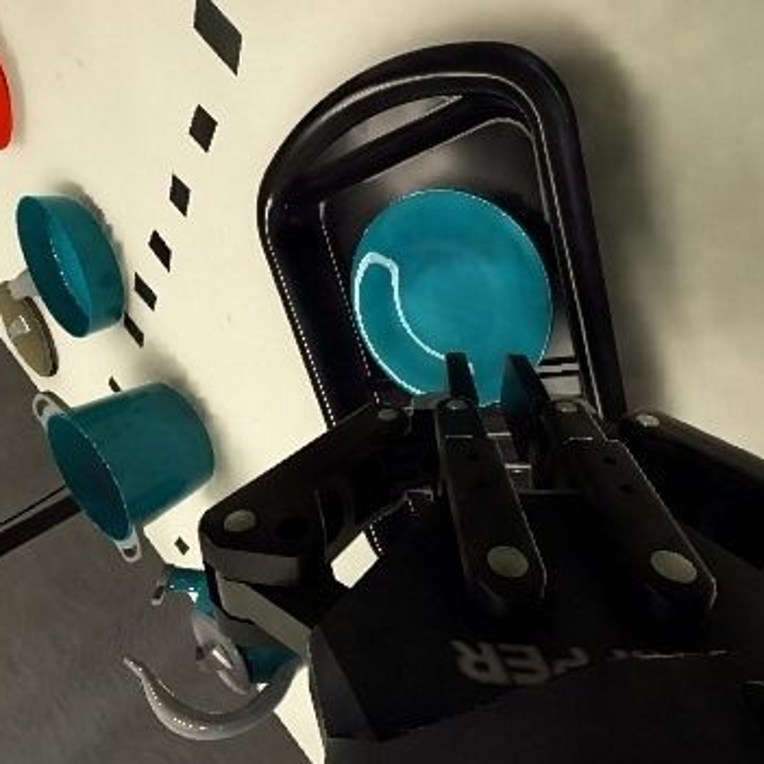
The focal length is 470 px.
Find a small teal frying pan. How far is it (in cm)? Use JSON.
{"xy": [51, 225], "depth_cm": 41.1}
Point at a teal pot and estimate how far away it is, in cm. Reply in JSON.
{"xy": [105, 471], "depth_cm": 42.8}
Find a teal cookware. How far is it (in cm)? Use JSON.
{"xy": [194, 723], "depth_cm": 31.4}
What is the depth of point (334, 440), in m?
0.109
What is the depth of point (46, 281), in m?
0.426
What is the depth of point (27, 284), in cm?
44.0
